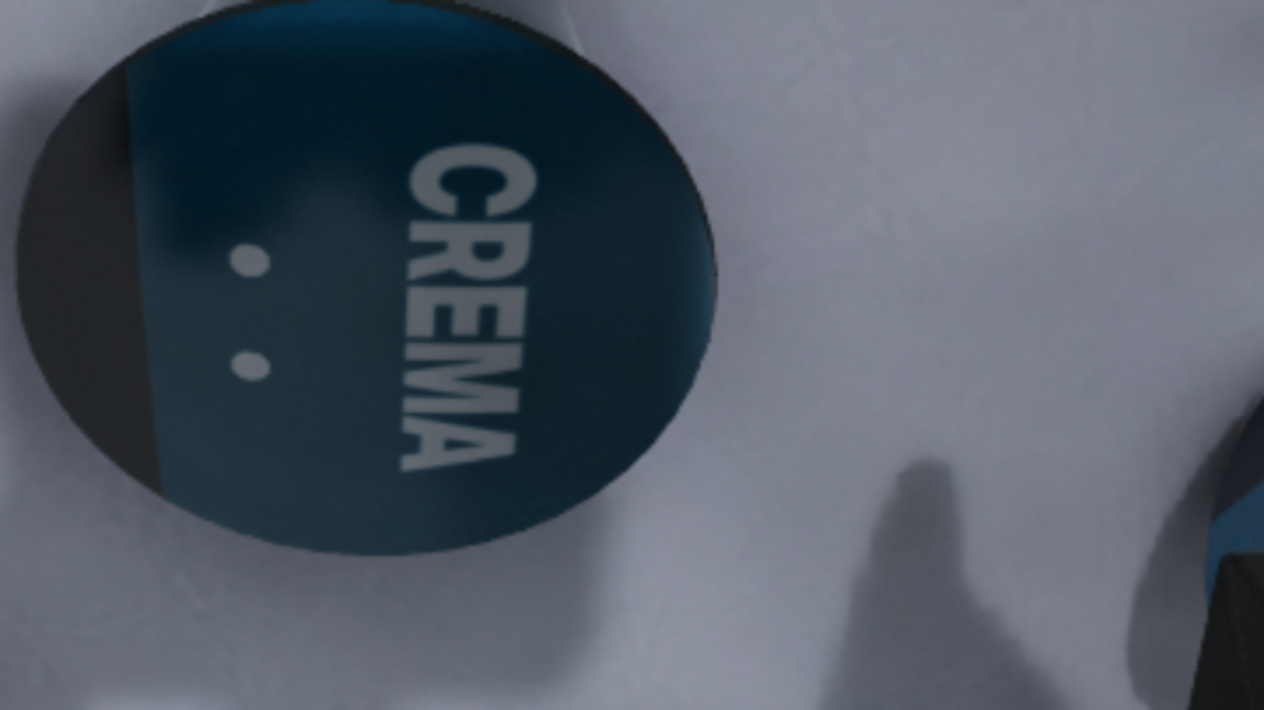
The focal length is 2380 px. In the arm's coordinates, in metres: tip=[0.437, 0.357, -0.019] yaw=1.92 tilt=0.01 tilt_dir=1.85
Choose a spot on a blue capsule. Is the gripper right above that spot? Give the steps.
Blue capsule: at (523, 320)
Spot straight below the gripper: (571, 361)
Error right in the picture ~ -0.002 m
Error up in the picture ~ 0.003 m
Picture right, in the arm's axes = (cos(yaw), sin(yaw)) = (cos(1.92), sin(1.92)) = (-0.342, 0.940)
Picture up, in the arm's axes = (-sin(yaw), cos(yaw)) = (-0.940, -0.342)
Move = error right * picture right + error up * picture up = -0.002 * (-0.342, 0.940) + 0.003 * (-0.940, -0.342) = (-0.002, -0.003) m
Target = tip + move = (0.437, 0.357) + (-0.002, -0.003) = (0.435, 0.354) m
Distance to move = sqrt((-0.002)**2 + (-0.003)**2) = 0.004 m
Lined up (within 0.02 m)? 0.004 < 0.02, so yes
